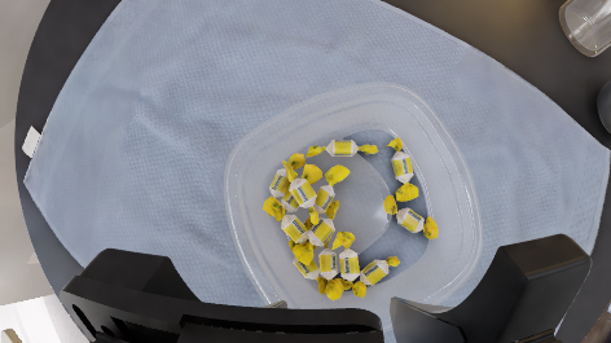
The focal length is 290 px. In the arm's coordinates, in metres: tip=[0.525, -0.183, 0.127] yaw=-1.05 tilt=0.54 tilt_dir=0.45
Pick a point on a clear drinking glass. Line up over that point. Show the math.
Clear drinking glass: pixel (584, 20)
Spot straight below the gripper: (334, 274)
Gap right in the image ~ 0.335 m
Gap up in the image ~ 0.258 m
Image right, in the arm's axes = (cos(yaw), sin(yaw)) = (cos(-1.05), sin(-1.05)) = (0.498, -0.867)
Image up, in the arm's axes = (-sin(yaw), cos(yaw)) = (0.867, 0.498)
Move = gap right * image right + gap up * image up = 0.335 * (0.498, -0.867) + 0.258 * (0.867, 0.498) = (0.391, -0.162) m
New position = tip + move = (0.525, -0.183) + (0.391, -0.162) = (0.916, -0.345) m
Length of the move = sqrt(0.391**2 + (-0.162)**2) = 0.423 m
Already lined up (within 0.02 m)? 0.423 >= 0.02, so no
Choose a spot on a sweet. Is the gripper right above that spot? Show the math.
Sweet: pixel (300, 188)
Spot straight below the gripper: (334, 274)
Gap right in the image ~ -0.024 m
Gap up in the image ~ 0.071 m
Image right, in the arm's axes = (cos(yaw), sin(yaw)) = (cos(-1.05), sin(-1.05)) = (0.498, -0.867)
Image up, in the arm's axes = (-sin(yaw), cos(yaw)) = (0.867, 0.498)
Move = gap right * image right + gap up * image up = -0.024 * (0.498, -0.867) + 0.071 * (0.867, 0.498) = (0.050, 0.056) m
New position = tip + move = (0.525, -0.183) + (0.050, 0.056) = (0.575, -0.127) m
Length of the move = sqrt(0.050**2 + 0.056**2) = 0.075 m
Lined up (within 0.02 m)? 0.075 >= 0.02, so no
